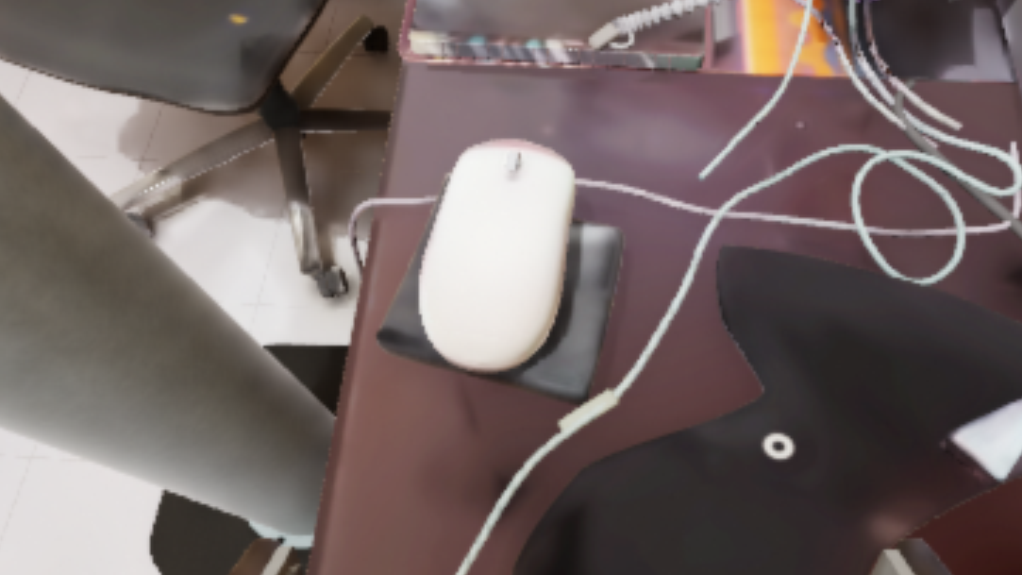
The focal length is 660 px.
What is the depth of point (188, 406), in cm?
54.7
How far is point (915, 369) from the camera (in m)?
0.31
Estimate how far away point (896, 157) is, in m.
0.36
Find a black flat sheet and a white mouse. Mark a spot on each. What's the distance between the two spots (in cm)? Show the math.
Black flat sheet: pixel (615, 573), depth: about 27.9 cm
White mouse: pixel (496, 270), depth: about 27.6 cm
Difference across the image: about 13.7 cm
Depth difference = 27.9 - 27.6 = 0.3 cm
Total distance = sqrt(difference across the image^2 + depth difference^2) = sqrt(13.7^2 + 0.3^2) = 13.7 cm
